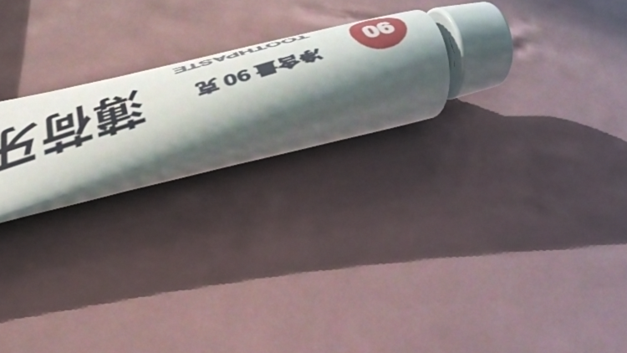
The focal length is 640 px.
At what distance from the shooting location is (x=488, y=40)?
0.191 metres

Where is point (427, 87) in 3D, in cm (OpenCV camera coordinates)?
(3.3, -2.6, 18.7)

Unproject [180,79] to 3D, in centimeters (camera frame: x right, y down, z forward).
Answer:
(-3.7, -2.7, 17.8)

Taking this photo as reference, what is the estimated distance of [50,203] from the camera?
0.156 meters

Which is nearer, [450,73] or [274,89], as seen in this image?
[274,89]

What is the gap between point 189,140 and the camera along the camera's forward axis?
16.7 cm

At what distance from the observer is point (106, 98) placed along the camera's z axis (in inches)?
6.92

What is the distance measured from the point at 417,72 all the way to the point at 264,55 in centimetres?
4.4

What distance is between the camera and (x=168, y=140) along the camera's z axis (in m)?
0.166

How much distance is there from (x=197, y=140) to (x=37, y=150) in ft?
0.137

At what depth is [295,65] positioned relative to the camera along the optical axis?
17.9 centimetres

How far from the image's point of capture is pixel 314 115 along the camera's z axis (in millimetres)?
177

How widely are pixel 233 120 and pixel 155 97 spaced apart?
0.91 inches

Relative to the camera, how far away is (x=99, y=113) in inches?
6.74

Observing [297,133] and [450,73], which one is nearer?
[297,133]

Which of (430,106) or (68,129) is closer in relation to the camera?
(68,129)
